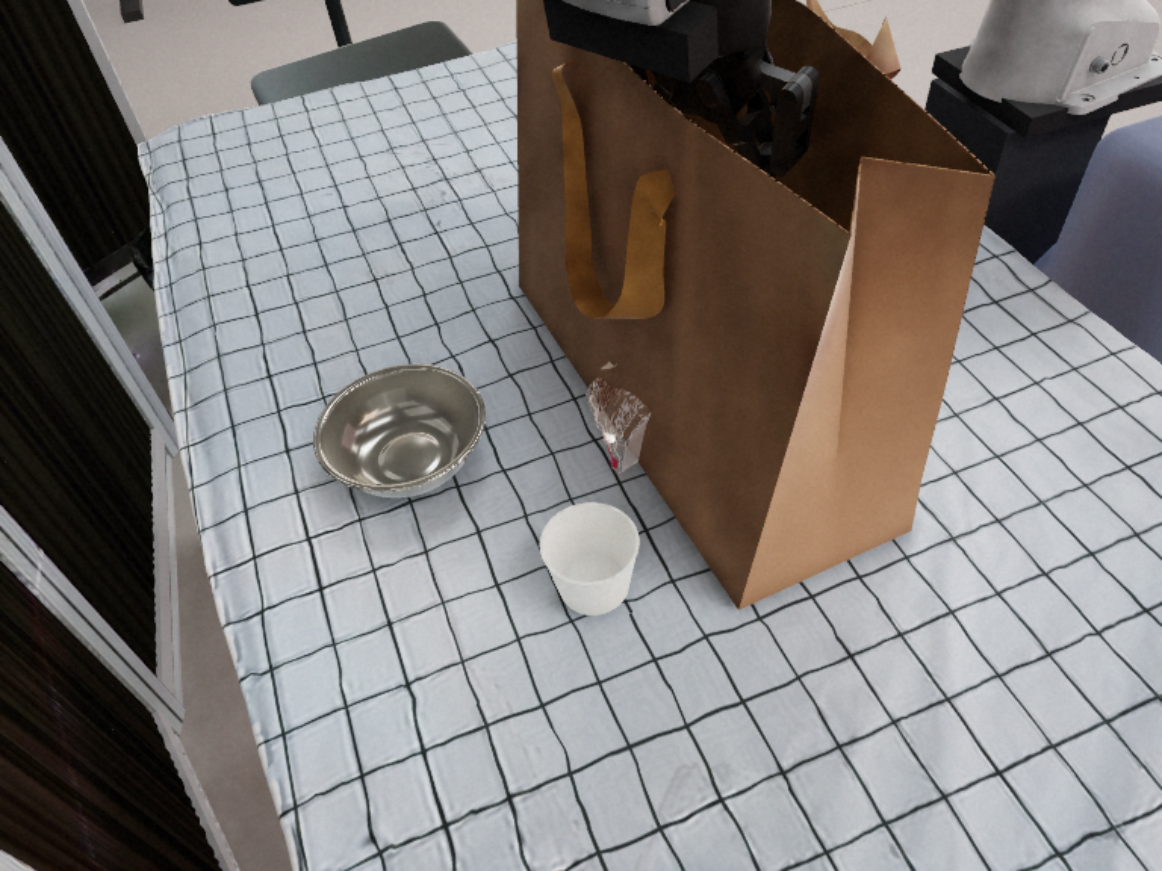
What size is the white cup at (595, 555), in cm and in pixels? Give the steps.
Real span ≈ 7.2 cm
Edge pixels: (572, 506), (618, 604)
Span in the image = √((618 - 572)² + (604 - 506)²) = 108 px
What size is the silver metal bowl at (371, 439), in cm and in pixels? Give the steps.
Real span ≈ 12.9 cm
Edge pixels: (314, 430), (483, 430)
Span in the image = 483 - 314 = 169 px
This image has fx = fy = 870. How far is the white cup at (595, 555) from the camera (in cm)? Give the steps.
Depth = focal length · real span / span in the image = 870 · 7.2 / 108 = 58.0 cm
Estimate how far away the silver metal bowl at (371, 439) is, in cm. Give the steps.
Depth = focal length · real span / span in the image = 870 · 12.9 / 169 = 66.4 cm
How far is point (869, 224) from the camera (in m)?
0.429
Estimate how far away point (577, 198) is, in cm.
59.5
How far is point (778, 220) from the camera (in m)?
0.409
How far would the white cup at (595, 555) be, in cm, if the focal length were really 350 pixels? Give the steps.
Depth = focal length · real span / span in the image = 350 · 7.2 / 108 = 23.3 cm
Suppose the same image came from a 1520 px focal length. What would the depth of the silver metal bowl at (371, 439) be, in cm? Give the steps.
Depth = focal length · real span / span in the image = 1520 · 12.9 / 169 = 116.0 cm
